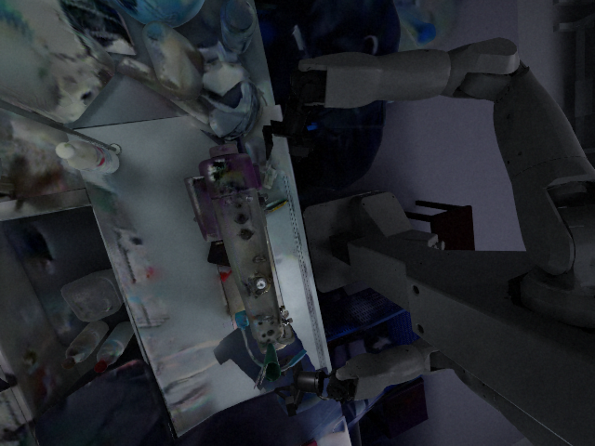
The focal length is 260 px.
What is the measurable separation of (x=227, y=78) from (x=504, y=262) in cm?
90.4

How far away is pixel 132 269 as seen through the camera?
75.3 cm

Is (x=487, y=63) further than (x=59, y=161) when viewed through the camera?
No

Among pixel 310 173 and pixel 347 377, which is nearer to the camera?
pixel 347 377

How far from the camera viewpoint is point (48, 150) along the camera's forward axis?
67.0 centimetres

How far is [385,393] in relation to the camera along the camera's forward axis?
1259mm

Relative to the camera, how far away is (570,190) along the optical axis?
46.3cm

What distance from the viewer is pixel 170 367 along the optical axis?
81.8cm

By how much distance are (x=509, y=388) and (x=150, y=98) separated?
3.530 ft

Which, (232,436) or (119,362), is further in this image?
(232,436)

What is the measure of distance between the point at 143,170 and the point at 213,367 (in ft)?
2.155

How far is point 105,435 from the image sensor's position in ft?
2.461

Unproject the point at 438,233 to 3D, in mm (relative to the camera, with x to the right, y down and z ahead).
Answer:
(773, 59, 1427)

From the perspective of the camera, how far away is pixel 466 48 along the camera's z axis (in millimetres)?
564

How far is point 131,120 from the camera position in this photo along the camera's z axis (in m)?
0.708

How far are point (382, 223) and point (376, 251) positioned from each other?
0.361 m

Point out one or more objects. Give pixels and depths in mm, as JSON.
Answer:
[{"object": "translucent plastic container", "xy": [85, 302], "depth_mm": 691}]

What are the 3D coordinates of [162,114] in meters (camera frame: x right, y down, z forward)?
(-0.379, -0.303, 0.728)
